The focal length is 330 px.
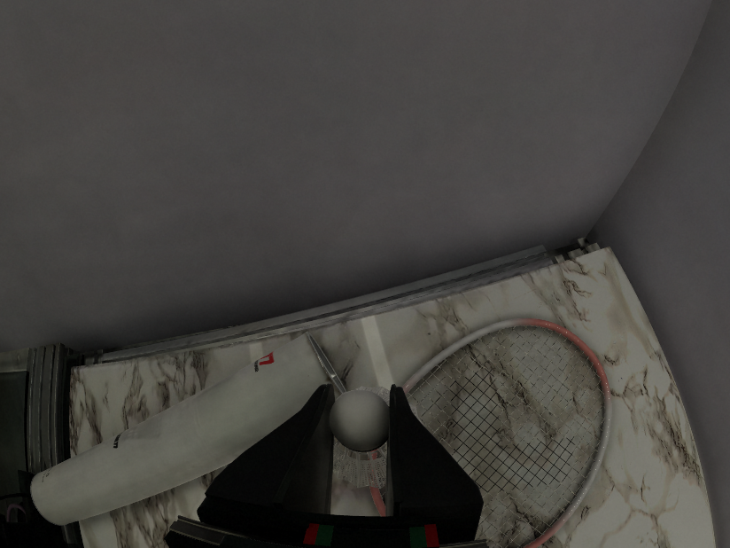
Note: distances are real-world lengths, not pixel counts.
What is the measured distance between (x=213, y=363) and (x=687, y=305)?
480 mm

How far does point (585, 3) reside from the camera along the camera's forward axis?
0.115 m

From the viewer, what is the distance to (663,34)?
0.123 m

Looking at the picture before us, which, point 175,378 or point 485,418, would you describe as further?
point 175,378

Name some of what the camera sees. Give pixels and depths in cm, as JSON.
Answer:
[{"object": "badminton racket", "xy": [499, 326], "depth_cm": 28.8}, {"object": "white shuttlecock tube", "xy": [181, 450], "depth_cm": 21.0}]

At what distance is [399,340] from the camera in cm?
30.4

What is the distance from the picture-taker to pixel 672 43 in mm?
128

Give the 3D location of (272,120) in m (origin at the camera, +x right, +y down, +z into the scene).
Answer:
(-0.052, -0.083, 0.165)

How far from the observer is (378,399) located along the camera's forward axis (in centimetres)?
13.0

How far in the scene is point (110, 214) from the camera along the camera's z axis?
0.190m

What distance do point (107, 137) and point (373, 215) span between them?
196mm

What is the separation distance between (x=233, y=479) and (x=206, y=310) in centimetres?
28.7

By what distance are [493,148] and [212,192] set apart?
19.6cm

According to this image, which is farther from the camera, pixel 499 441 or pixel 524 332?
pixel 524 332

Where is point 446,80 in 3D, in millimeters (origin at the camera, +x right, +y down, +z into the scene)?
(44, -108, 160)

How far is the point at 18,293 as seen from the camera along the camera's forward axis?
23.0 cm

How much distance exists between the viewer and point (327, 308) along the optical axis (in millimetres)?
340

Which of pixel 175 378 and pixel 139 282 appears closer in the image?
pixel 139 282
